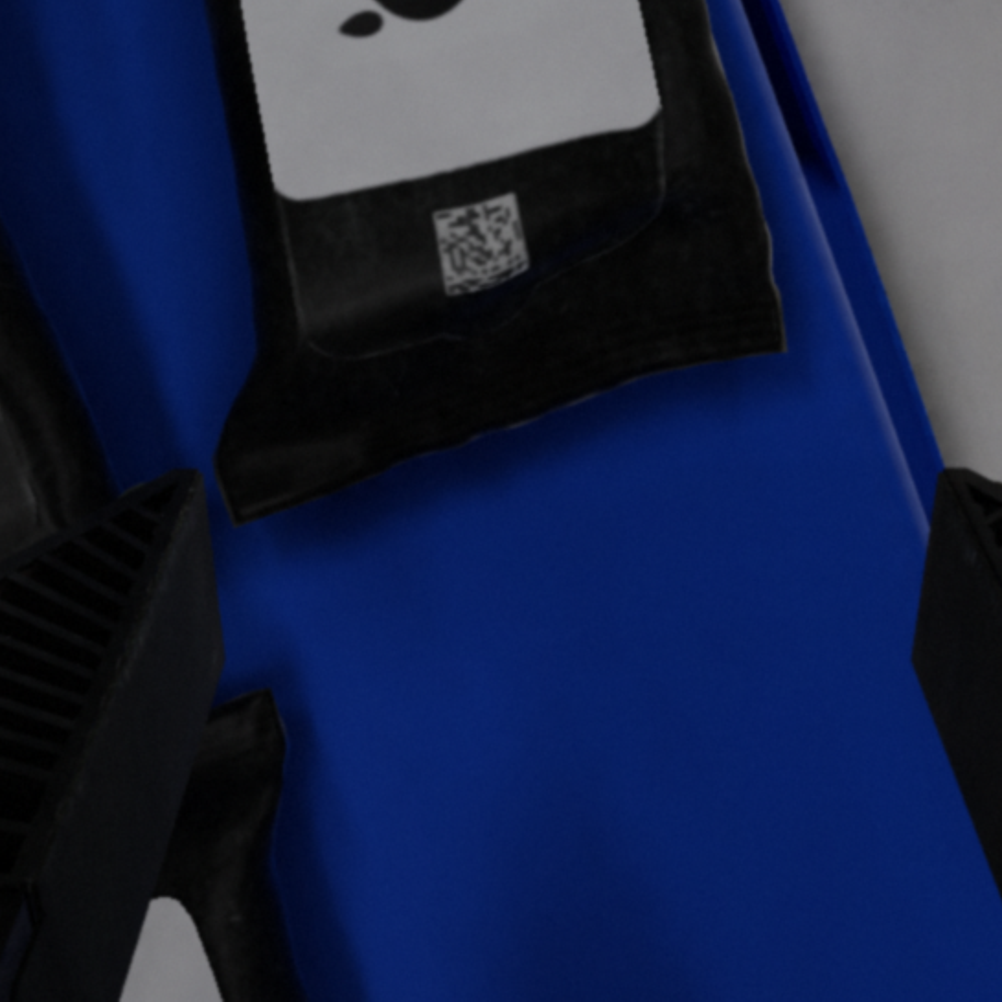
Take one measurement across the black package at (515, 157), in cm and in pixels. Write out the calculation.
Physical size ≈ 7.2 cm
Endpoints: (233, 174), (744, 145)
Size in the image = √((744 - 233)² + (174 - 145)²) = 512 px
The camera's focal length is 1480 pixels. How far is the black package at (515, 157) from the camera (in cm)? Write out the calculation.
Distance = focal length · physical size / size in the image = 1480 · 7.2 / 512 = 20.8 cm
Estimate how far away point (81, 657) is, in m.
0.13
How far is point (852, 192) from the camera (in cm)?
31.6
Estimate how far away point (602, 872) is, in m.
0.23
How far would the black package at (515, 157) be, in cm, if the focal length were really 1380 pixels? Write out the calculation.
Distance = focal length · physical size / size in the image = 1380 · 7.2 / 512 = 19.4 cm
